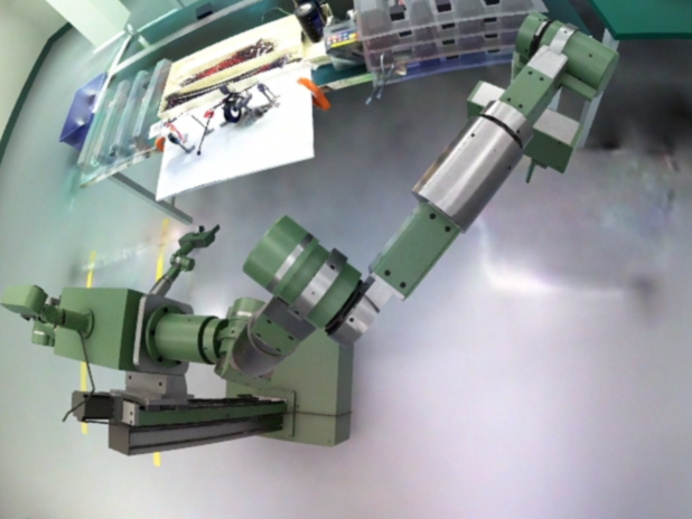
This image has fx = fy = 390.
Is it more than 3 m from the camera to the clear moulded plastic tray located at <106, 131>? Return a boolean.
False
How far into the scene is point <243, 492>, counting from the camera?
The depth is 1.67 m.
Which object has the greater depth, point <432, 490> or point <326, 181>?
Point <326, 181> is farther.
